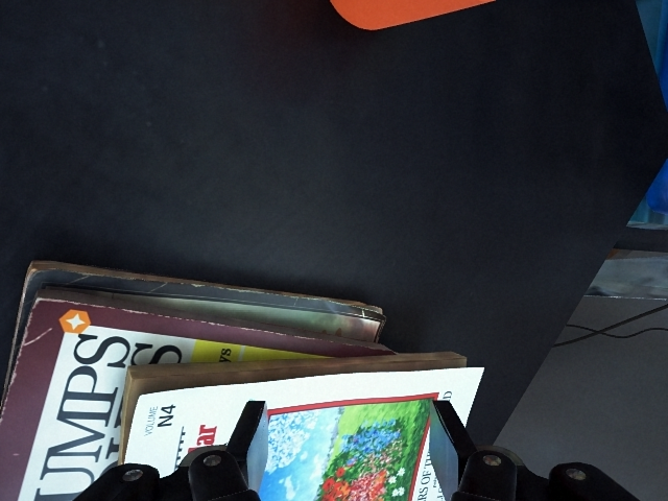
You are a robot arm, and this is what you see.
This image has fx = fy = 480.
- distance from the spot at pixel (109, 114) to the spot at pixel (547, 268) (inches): 13
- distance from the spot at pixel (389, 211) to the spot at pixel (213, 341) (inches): 5
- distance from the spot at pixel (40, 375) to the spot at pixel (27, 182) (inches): 3
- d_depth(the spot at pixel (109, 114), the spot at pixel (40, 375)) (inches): 1
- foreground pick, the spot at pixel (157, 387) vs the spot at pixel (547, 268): spot at pixel (157, 387)
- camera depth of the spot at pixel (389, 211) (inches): 12
